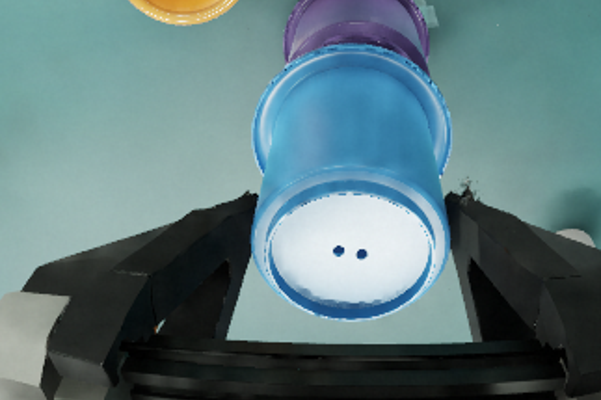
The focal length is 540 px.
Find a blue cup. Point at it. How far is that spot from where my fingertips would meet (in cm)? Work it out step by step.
Where the fingertips would meet: at (351, 202), depth ≈ 16.5 cm
Blue cup: at (352, 201), depth ≈ 13.5 cm
Forward = object depth − fingertip depth = 13.5 − 16.5 = -3.0 cm
Right of the fingertips ≈ -0.2 cm
Down from the fingertips ≈ -0.2 cm
Total distance = √(forward² + right² + down²) = √((-3.0)² + (-0.2)² + (-0.2)²) = 3.0 cm
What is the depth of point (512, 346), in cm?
8.6
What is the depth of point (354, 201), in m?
0.135
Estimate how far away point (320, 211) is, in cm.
13.7
